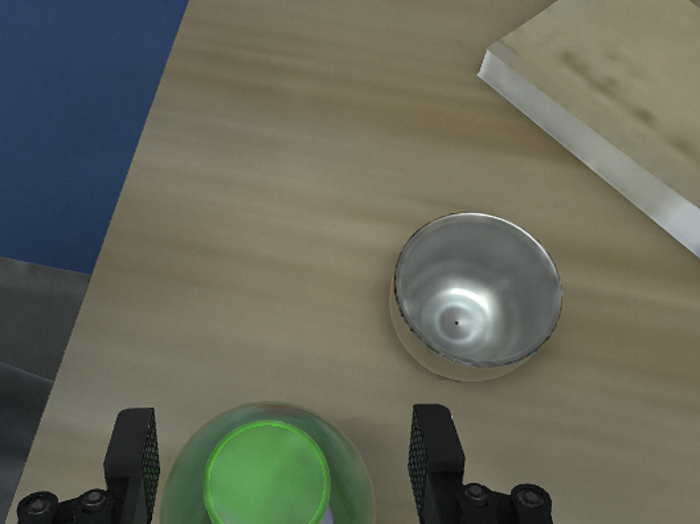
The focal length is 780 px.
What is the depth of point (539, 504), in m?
0.145
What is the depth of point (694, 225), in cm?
42.2
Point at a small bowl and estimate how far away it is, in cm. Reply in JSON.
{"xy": [447, 316], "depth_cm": 41.2}
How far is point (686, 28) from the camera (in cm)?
47.9
